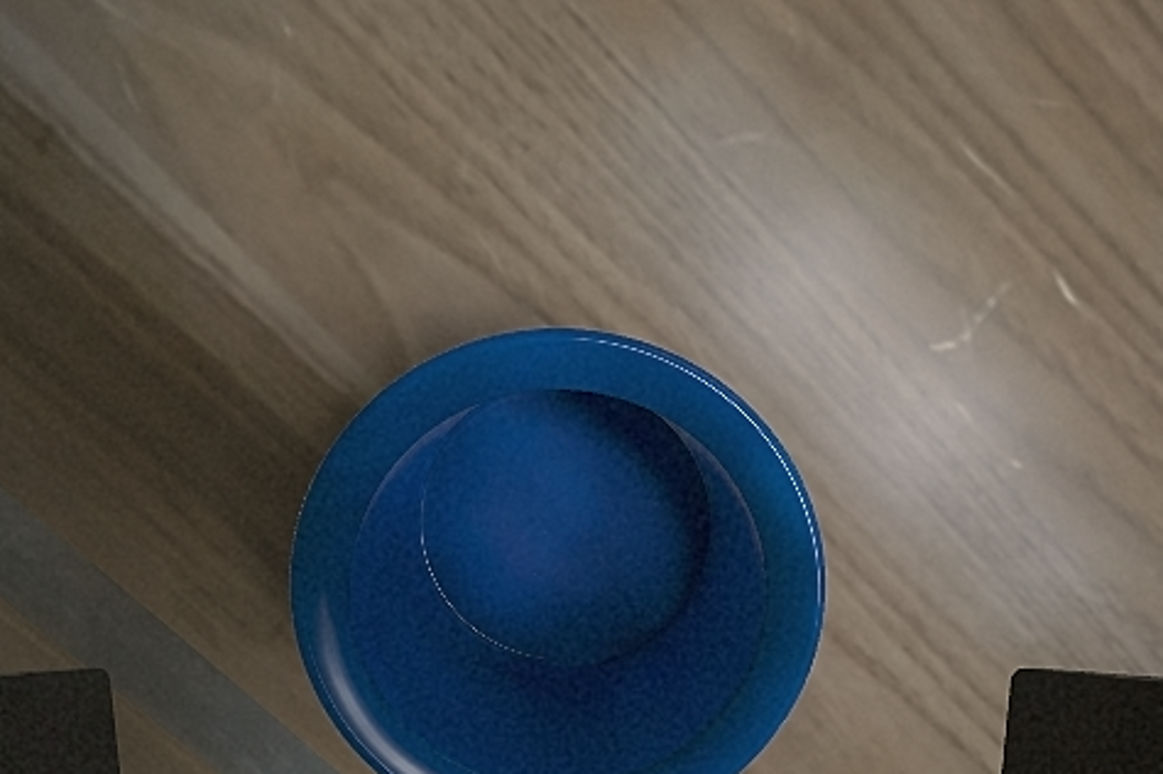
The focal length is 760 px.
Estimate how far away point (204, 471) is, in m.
0.159
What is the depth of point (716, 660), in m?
0.134
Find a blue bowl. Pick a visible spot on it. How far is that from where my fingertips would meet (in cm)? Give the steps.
Where the fingertips would meet: pixel (560, 727), depth ≈ 8.5 cm
Blue bowl: pixel (459, 635), depth ≈ 15.9 cm
Ahead = object depth − fingertip depth = 15.9 − 8.5 = 7.4 cm
Right of the fingertips ≈ -2.3 cm
Down from the fingertips ≈ 0.6 cm
Straight-line distance = √(ahead² + right² + down²) = √(7.4² + (-2.3)² + 0.6²) = 7.8 cm
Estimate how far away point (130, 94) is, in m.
0.146
